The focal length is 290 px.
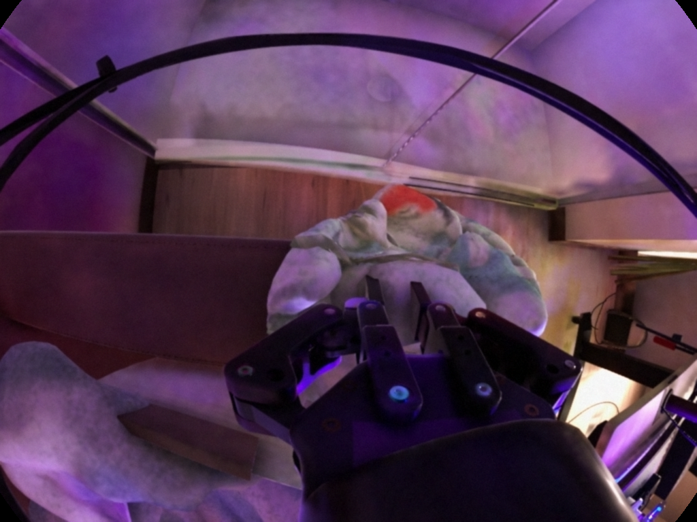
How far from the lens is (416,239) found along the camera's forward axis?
0.765 feet

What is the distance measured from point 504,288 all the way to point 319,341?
0.435ft

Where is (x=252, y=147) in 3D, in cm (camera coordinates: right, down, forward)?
(-29.4, -34.6, 80.1)

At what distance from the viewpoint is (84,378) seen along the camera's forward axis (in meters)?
0.101

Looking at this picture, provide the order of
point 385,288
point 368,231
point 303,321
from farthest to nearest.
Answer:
point 368,231
point 385,288
point 303,321

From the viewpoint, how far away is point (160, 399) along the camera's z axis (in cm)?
14.9

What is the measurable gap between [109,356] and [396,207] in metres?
0.444

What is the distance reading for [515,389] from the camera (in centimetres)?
7.8

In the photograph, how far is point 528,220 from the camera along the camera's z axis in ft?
3.316

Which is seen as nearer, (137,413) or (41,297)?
(137,413)

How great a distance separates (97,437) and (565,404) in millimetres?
1614

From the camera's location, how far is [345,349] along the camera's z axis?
4.83 inches

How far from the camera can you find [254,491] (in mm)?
169

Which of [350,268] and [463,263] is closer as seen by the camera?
[350,268]

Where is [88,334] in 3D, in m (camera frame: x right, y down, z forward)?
(-0.237, 0.067, 0.181)

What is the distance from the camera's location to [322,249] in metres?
0.154

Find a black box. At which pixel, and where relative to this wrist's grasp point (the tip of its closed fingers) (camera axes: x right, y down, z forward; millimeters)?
(620, 332), offset (1434, 368, 852)

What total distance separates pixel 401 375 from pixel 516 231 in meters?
1.141
